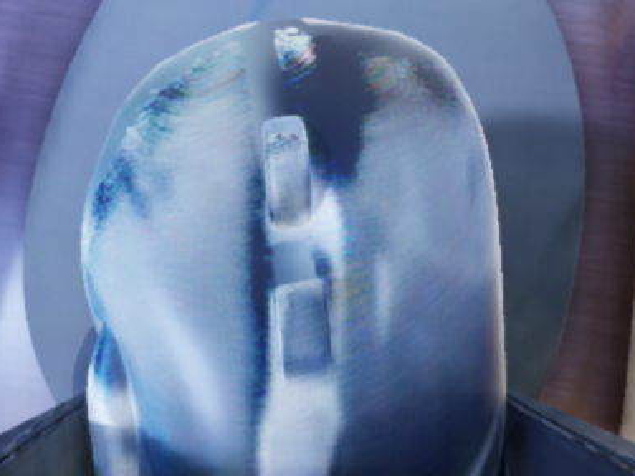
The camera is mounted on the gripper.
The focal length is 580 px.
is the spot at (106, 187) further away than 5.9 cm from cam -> Yep.
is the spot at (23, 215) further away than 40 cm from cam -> Nope.
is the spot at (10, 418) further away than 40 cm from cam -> Nope.
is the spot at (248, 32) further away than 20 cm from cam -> Nope.
